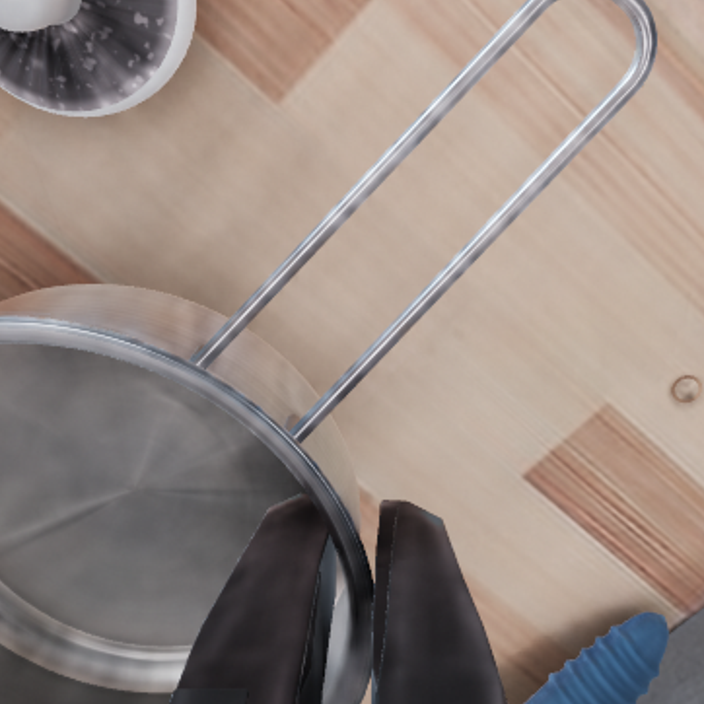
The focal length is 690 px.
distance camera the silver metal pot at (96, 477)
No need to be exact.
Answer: The silver metal pot at (96, 477) is at a depth of 15 cm.
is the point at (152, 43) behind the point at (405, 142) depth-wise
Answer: Yes
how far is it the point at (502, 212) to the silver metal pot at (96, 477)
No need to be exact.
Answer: Taking depth into account, the point at (502, 212) and the silver metal pot at (96, 477) are 10 cm apart.
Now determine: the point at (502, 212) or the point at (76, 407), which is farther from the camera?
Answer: Between the point at (502, 212) and the point at (76, 407), the greater distance from the camera belongs to the point at (76, 407).
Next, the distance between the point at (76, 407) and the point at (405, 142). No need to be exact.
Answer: A straight line from the point at (76, 407) to the point at (405, 142) would be 9 cm long.
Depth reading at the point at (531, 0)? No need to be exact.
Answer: From the lens, the point at (531, 0) is about 7 cm away.
